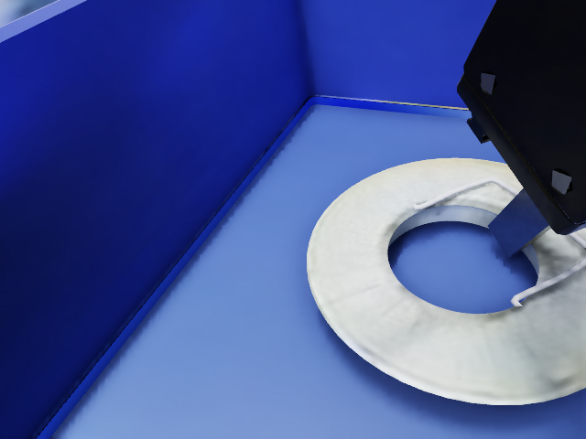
Does the bent wire at [474, 185] lie beyond 100 millimeters of the camera?
yes
Which sits closer to the camera, the surface at [6, 308] or the surface at [488, 81], in this frame?
the surface at [488, 81]
Range to the surface at [38, 318] (millimetres)?
157 millimeters
Looking at this photo, is the surface at [147, 273] farther from the camera than the surface at [323, 362]?
yes
Tell me how far into the scene the surface at [110, 75] sits, measured from the camera. Report lengths in millimetres.
164 millimeters
From this vantage point, how far off is the surface at [574, 118] (millimetres)?
81 millimeters
